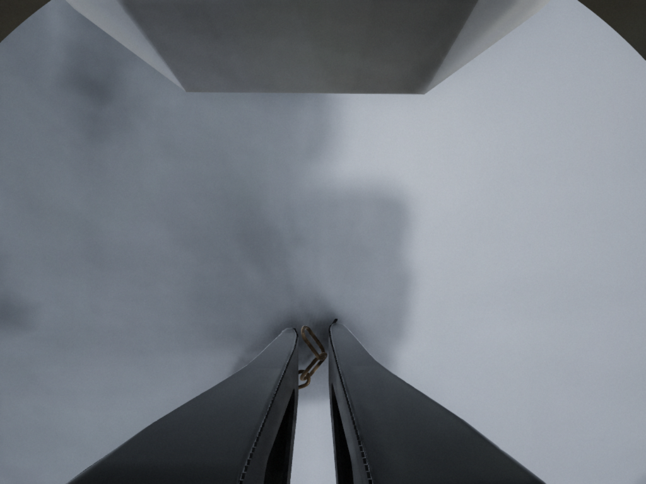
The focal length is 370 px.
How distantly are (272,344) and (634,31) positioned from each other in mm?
89

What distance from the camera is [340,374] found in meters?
0.071

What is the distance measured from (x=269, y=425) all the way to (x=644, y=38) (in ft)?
0.195

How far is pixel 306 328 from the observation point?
0.107 m

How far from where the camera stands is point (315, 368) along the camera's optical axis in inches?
4.44

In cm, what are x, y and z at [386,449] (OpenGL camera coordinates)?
(0.8, -2.5, -4.5)

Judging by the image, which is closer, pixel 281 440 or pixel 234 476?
pixel 234 476

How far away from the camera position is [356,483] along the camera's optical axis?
0.051m

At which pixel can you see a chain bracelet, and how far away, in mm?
(320, 356), 107 mm

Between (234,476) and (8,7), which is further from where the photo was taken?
(234,476)

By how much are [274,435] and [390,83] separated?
58mm

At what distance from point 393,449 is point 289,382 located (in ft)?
0.134

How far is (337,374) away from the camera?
2.89 inches

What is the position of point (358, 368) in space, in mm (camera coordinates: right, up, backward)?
(7, -25, -72)

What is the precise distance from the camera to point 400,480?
3.9 centimetres

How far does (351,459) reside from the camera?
55 mm

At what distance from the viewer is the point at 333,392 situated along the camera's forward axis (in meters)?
0.094

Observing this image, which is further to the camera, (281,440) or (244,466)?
(281,440)
